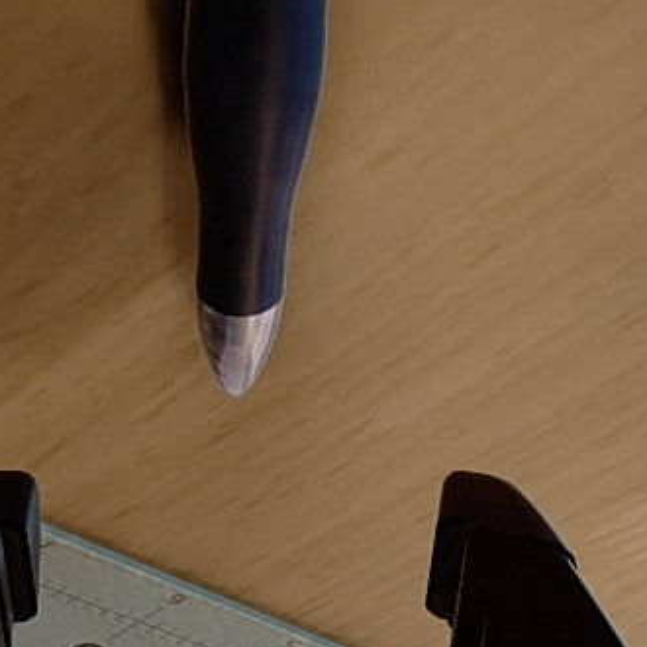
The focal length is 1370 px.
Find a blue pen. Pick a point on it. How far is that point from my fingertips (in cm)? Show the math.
Where the fingertips would meet: pixel (192, 505), depth ≈ 12.1 cm
Blue pen: pixel (267, 32), depth ≈ 11.1 cm
Ahead = object depth - fingertip depth = 11.1 - 12.1 = -1.0 cm
Right of the fingertips ≈ 0.6 cm
Down from the fingertips ≈ -3.9 cm
Distance = √(ahead² + right² + down²) = √((-1.0)² + 0.6² + (-3.9)²) = 4.1 cm
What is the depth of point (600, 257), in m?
0.155
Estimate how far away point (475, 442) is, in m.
0.182
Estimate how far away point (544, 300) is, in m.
0.160
